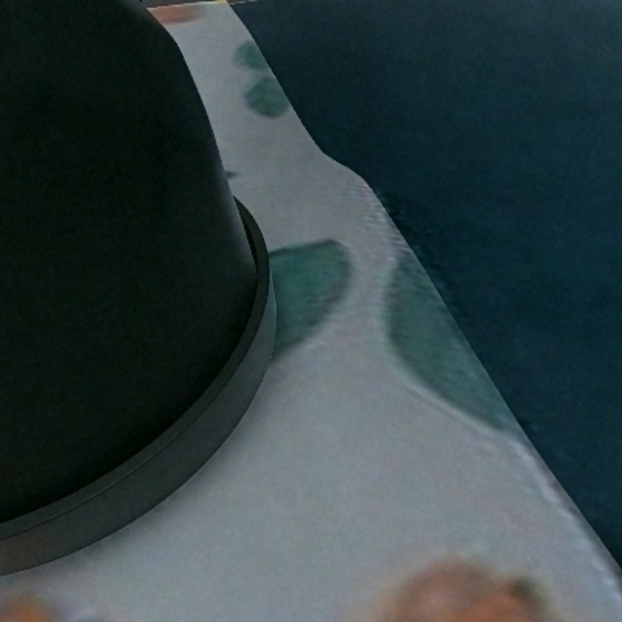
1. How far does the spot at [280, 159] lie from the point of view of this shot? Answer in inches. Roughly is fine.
6 inches
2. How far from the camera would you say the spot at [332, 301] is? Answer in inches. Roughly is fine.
4 inches
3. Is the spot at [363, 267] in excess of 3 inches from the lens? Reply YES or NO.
YES
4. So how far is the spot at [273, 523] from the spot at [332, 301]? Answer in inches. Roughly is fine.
2 inches
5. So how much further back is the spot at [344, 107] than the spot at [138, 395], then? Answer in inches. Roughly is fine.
3 inches
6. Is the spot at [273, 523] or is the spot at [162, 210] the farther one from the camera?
the spot at [273, 523]
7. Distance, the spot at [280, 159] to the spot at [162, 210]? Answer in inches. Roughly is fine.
3 inches
